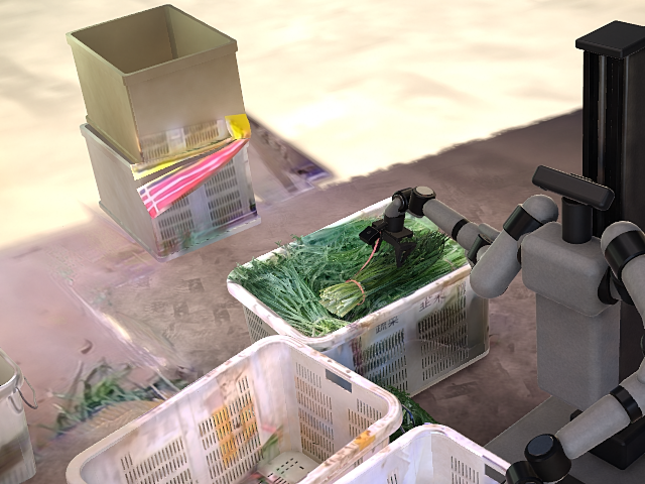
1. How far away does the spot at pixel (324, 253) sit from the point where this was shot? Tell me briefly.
Its depth is about 3.17 metres.
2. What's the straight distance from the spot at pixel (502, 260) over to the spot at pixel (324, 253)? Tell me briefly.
It comes to 0.94 metres.
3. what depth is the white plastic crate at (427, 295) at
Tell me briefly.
About 2.96 metres.
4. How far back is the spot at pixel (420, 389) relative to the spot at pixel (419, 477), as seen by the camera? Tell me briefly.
0.62 metres behind.
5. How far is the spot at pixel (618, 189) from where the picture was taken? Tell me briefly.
I'd say 2.17 metres.
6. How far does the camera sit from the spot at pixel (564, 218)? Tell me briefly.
It's roughly 2.17 metres from the lens.
